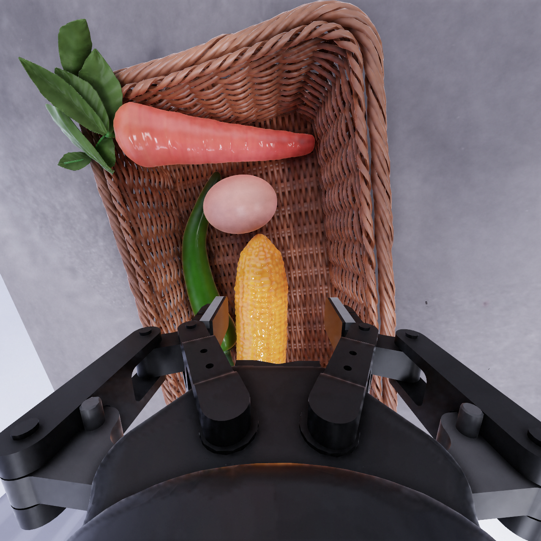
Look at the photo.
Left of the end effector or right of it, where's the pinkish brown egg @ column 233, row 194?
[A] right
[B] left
B
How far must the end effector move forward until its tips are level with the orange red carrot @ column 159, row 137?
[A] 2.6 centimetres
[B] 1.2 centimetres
A
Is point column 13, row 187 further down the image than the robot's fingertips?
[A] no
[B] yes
A
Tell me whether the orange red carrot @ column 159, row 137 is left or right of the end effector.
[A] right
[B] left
B
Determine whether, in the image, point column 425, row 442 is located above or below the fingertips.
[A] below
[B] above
A
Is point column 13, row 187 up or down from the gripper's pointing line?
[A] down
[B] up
B
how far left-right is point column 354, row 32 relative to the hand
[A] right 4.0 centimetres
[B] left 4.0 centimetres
A
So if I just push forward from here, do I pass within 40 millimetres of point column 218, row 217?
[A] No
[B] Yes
A
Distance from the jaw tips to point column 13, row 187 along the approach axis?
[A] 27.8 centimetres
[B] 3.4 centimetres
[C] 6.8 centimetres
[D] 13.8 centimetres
D
